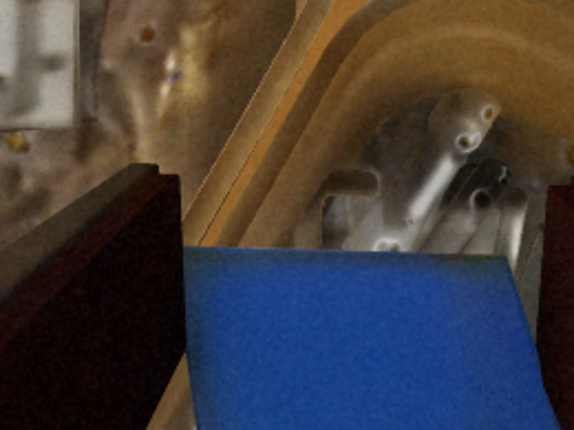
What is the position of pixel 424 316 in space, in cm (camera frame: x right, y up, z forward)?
(1.7, -1.2, 7.8)

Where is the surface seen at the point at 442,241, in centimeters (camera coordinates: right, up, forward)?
(3.7, -0.5, 14.8)

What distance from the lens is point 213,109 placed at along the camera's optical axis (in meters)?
0.153

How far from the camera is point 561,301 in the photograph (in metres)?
0.066

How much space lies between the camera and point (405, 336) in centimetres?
7.8

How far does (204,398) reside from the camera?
80mm

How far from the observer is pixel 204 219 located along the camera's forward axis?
11.5cm

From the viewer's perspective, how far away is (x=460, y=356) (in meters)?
0.076

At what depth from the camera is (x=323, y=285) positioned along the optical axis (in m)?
0.080

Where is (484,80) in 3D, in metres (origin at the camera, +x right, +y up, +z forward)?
(0.049, 0.033, 0.146)

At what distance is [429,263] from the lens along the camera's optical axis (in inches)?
3.13

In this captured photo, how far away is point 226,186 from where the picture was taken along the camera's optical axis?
115 millimetres
